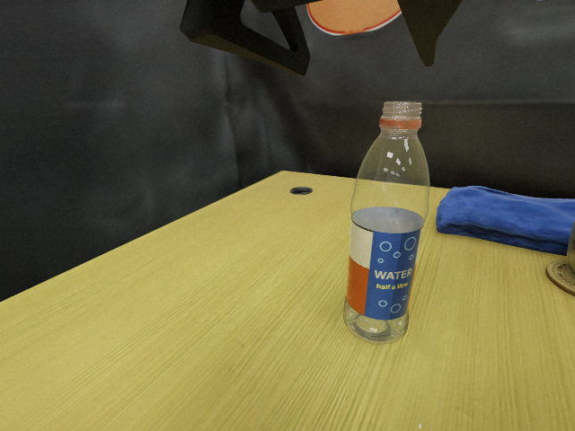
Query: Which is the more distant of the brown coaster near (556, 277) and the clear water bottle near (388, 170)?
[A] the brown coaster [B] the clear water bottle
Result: A
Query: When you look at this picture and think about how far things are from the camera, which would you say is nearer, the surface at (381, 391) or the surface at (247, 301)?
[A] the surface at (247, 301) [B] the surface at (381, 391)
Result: B
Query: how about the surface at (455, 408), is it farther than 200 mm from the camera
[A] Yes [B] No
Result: A
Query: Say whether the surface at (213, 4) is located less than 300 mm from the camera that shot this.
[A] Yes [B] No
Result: A
